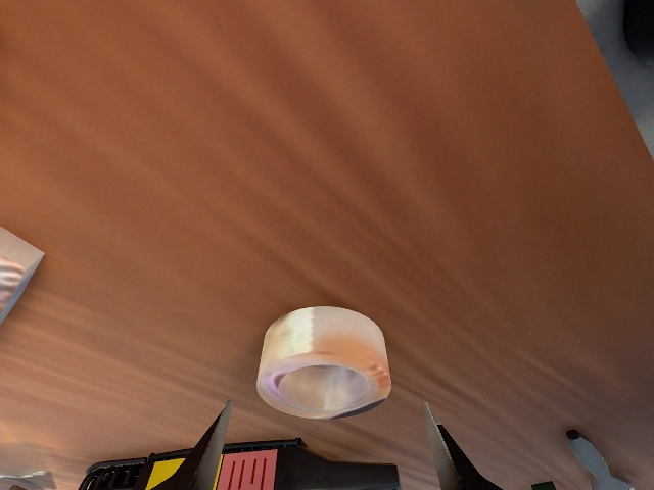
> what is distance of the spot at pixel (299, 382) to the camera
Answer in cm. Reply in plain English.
Around 13.6cm.
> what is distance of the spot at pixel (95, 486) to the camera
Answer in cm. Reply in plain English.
Around 20.0cm.
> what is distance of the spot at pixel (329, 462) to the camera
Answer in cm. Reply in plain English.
Around 18.9cm.
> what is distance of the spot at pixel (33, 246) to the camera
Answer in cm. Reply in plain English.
Around 10.1cm.
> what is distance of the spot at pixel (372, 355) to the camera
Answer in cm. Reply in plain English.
Around 11.0cm.
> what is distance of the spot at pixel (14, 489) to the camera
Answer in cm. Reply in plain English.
Around 23.0cm.
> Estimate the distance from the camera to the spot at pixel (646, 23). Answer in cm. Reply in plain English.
Looks like 24.8cm.
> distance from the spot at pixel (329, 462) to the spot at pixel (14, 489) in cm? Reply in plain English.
approx 23.1cm
